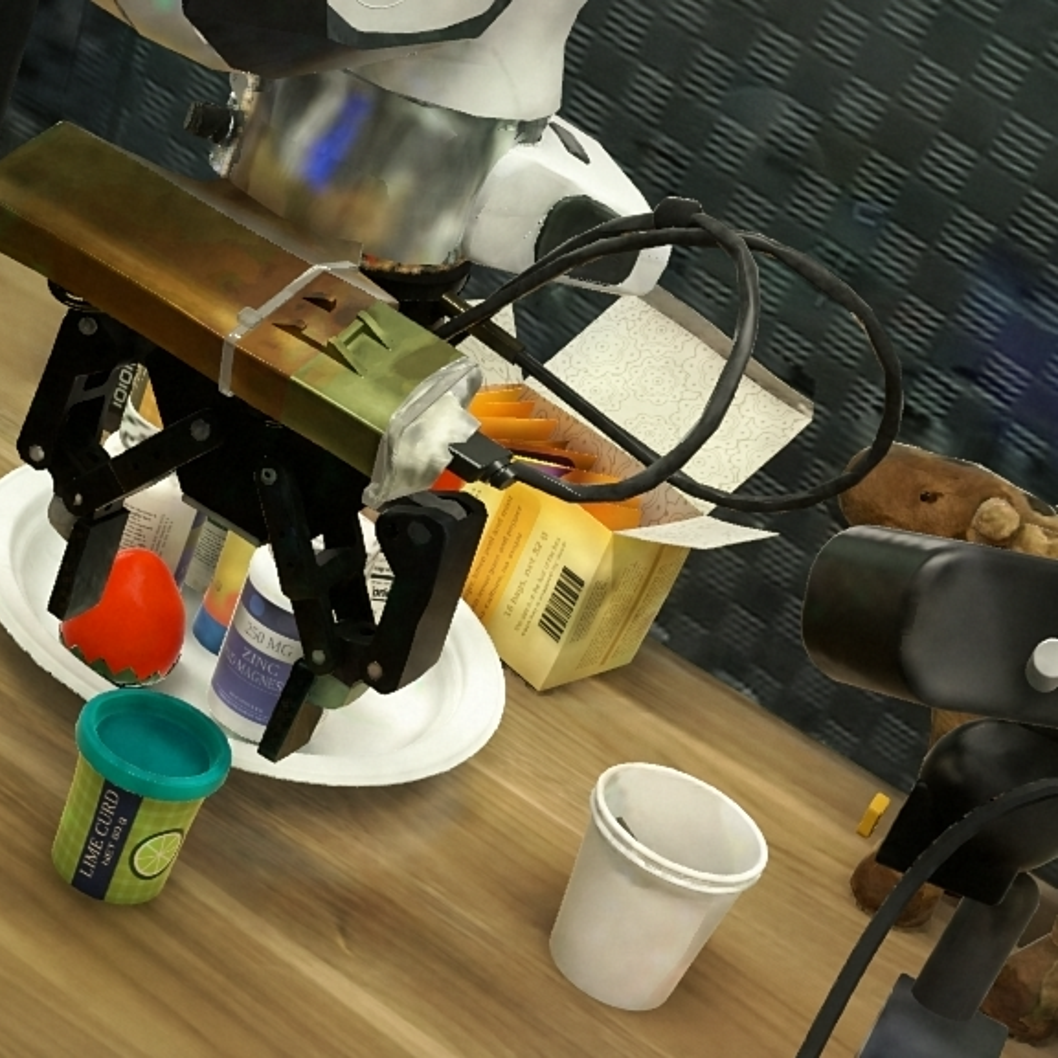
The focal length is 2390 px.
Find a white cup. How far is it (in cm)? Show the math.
Position in the image: (638, 956)
Edges: (593, 998), (701, 782)
Size in pixels = sqrt((701 - 593)^2 + (998 - 782)^2) = 241 px
True size: about 8.4 cm
Depth = focal length * true size / size in pixels = 2390 * 8.4 / 241 = 83.3 cm
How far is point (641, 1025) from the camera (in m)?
0.81
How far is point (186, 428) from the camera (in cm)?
70.4
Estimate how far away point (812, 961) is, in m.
0.88
